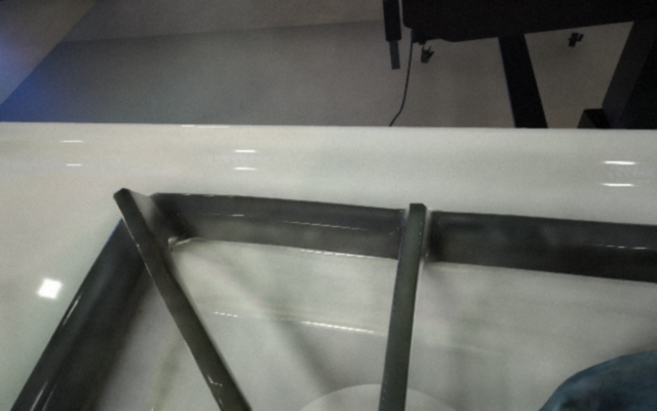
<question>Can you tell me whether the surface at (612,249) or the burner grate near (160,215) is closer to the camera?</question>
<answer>surface at (612,249)</answer>
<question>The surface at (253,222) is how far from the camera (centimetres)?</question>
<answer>17.1</answer>
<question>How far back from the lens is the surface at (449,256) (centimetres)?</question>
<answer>15.1</answer>
